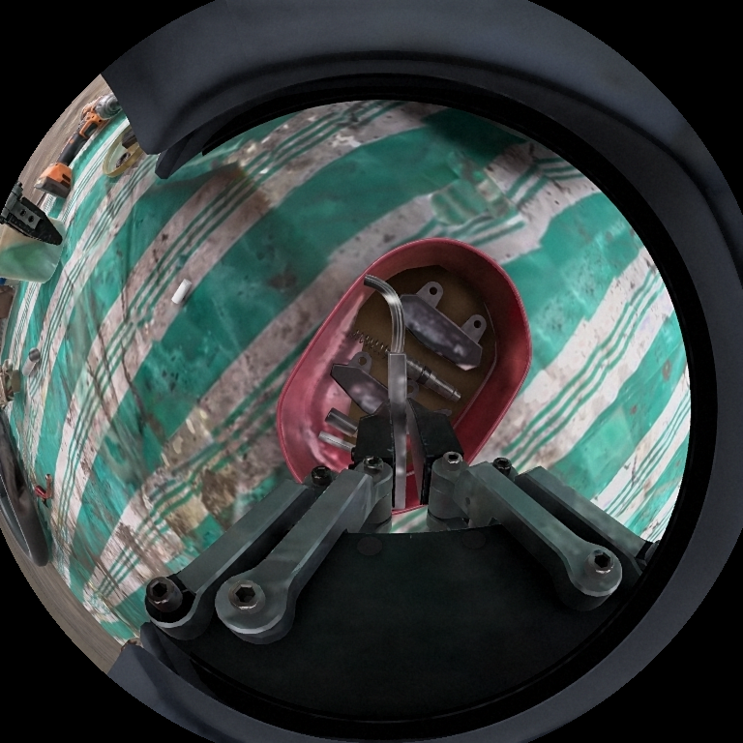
How far to the side of the end effector does the grey stepped metal cylinder seen at 420,369 lie?
right by 0.02 meters

Would the gripper still be short of the grey stepped metal cylinder seen at 420,369 after advancing 0.028 meters in the direction it points? True or false?
true

